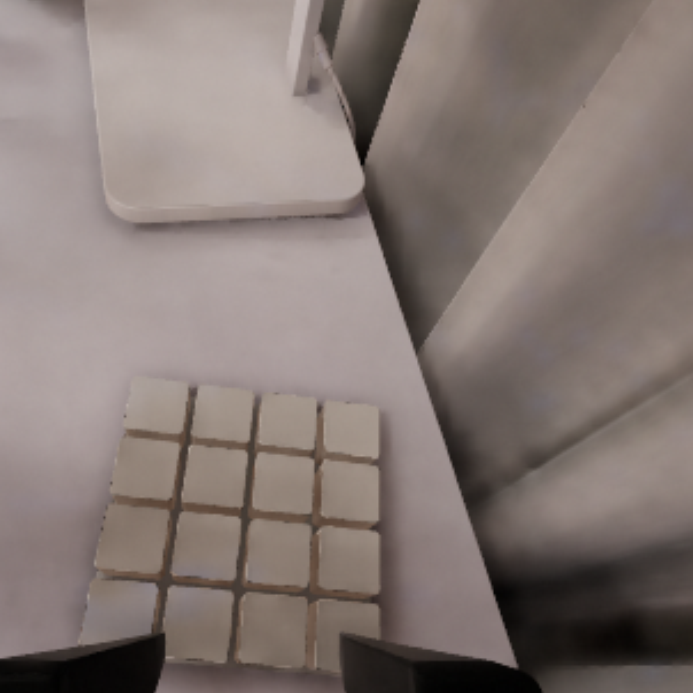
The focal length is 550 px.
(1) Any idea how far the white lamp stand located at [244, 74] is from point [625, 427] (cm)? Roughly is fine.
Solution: 32 cm
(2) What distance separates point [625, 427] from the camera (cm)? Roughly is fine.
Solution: 25 cm
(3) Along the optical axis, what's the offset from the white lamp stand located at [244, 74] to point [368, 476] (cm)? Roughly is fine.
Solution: -13 cm
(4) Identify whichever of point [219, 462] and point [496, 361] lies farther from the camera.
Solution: Point [496, 361]
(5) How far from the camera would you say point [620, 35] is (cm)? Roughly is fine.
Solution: 34 cm
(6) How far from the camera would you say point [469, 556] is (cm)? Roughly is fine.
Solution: 28 cm
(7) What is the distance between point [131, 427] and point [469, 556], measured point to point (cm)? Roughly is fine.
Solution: 18 cm
